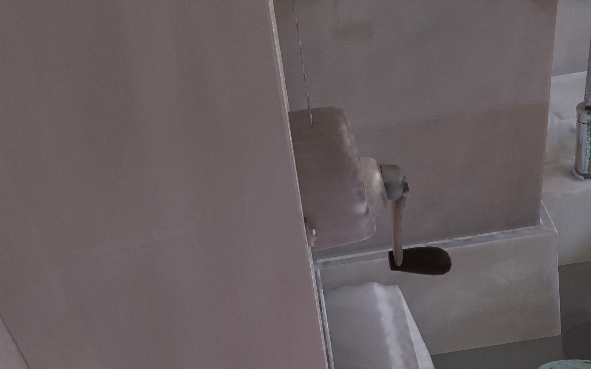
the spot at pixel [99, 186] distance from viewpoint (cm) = 55.0
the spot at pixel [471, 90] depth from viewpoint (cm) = 93.6
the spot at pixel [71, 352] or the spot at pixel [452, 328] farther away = spot at pixel [452, 328]
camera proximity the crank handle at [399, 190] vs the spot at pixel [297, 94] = crank handle at [399, 190]
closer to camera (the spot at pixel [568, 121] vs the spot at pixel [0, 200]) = spot at pixel [0, 200]
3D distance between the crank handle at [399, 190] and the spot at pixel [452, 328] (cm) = 52.8
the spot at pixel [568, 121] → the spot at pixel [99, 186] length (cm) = 91.0
